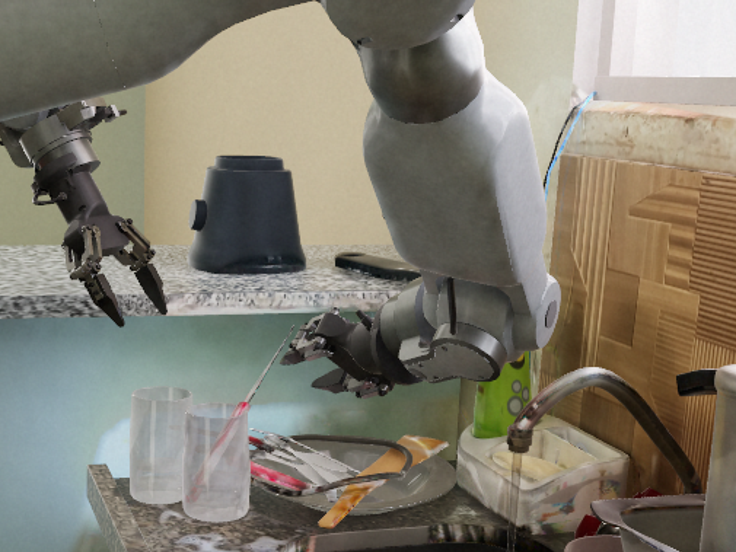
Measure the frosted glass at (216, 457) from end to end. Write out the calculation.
True size ≈ 13.1 cm
Edge pixels: (216, 401), (216, 522)
Apparent size = 522 - 401 = 121 px
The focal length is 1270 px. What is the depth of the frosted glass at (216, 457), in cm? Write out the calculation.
Distance = focal length × true size / apparent size = 1270 × 13.1 / 121 = 137.5 cm
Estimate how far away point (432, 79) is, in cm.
74.4
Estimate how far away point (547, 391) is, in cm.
107.8
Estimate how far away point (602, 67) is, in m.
1.457
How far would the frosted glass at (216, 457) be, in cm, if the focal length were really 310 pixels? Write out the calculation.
Distance = focal length × true size / apparent size = 310 × 13.1 / 121 = 33.6 cm
